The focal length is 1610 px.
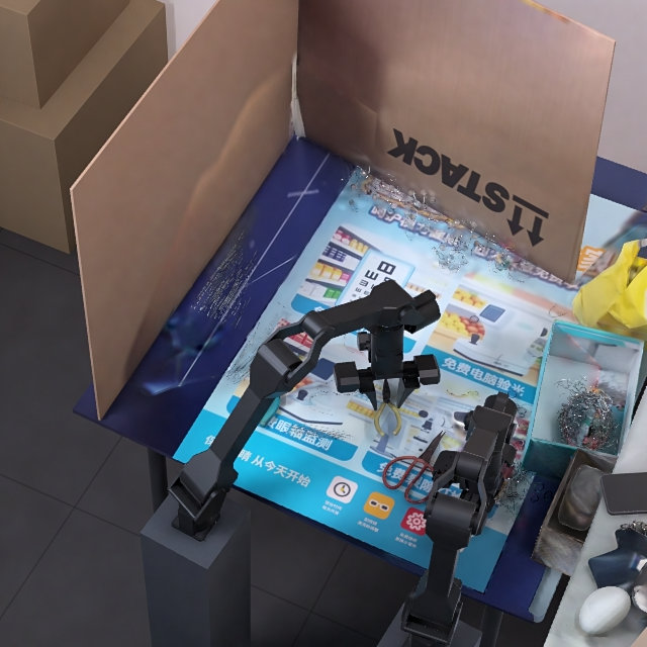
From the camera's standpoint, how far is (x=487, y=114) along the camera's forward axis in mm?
3023

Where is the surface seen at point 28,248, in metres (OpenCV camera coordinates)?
(-0.761, -0.194, 4.167)

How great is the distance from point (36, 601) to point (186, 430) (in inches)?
32.18

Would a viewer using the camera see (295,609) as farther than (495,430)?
Yes

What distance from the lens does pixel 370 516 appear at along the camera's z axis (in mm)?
2851

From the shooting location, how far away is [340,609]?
11.677 feet

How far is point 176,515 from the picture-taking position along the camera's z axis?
2.838 m

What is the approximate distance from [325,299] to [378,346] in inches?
13.37

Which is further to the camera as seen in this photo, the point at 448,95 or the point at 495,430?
the point at 448,95

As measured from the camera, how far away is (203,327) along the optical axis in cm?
309.8

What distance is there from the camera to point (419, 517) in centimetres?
285.3

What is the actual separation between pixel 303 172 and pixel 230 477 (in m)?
0.853

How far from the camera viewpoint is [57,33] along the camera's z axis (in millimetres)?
3819

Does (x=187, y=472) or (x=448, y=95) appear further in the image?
(x=448, y=95)

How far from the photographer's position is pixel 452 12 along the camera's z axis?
9.540 ft

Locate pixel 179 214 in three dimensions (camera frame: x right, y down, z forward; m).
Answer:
(-0.263, -0.198, 2.947)

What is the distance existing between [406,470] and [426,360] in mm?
201
